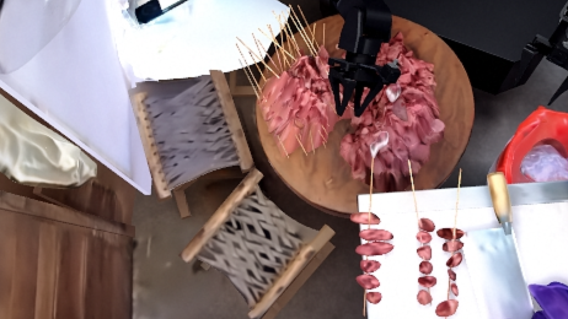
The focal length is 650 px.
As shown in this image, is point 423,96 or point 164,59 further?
point 164,59

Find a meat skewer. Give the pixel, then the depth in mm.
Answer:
(368, 249), 1197 mm

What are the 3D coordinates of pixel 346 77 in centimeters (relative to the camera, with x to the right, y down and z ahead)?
(11.3, -14.8, 118.0)

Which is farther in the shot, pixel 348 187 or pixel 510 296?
pixel 348 187

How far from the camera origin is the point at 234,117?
1.594 meters

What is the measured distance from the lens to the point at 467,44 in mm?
1593

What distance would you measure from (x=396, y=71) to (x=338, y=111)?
0.146 m

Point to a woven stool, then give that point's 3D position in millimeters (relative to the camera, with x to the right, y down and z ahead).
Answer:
(176, 138), at (-265, -53, 1597)

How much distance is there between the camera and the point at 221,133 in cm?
158.8

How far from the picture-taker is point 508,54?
157.7cm

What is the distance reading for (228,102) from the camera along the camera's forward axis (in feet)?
5.271

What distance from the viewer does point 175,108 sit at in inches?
63.85

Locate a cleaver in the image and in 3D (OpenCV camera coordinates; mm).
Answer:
(503, 258), at (395, 178, 1182)

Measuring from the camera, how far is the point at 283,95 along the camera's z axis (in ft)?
4.664

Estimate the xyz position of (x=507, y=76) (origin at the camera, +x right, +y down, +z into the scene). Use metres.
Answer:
(0.564, -0.210, 1.653)

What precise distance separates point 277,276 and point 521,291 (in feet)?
1.770

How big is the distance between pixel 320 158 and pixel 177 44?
50.2 cm

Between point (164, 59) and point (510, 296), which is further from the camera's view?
point (164, 59)

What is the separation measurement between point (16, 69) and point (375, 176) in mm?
735

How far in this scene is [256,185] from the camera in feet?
5.019
